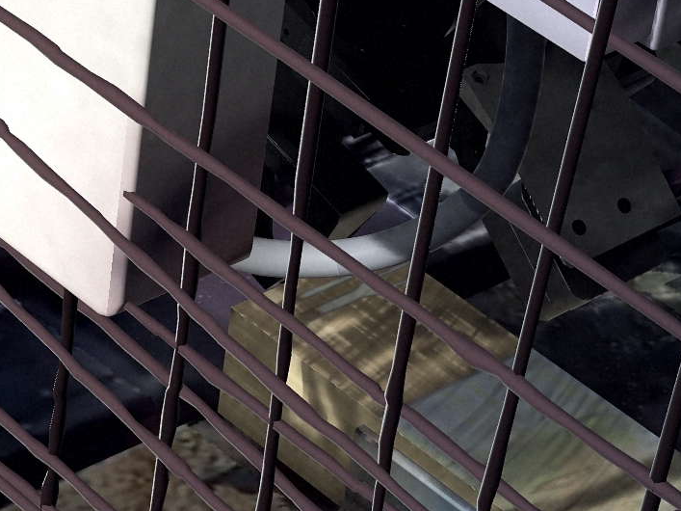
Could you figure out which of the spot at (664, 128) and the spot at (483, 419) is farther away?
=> spot at (664, 128)
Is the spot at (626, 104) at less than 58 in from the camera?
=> yes
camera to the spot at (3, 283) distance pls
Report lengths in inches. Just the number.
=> 50.3
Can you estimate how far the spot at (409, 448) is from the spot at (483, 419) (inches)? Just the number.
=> 1.1
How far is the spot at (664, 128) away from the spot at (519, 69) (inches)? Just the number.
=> 23.4
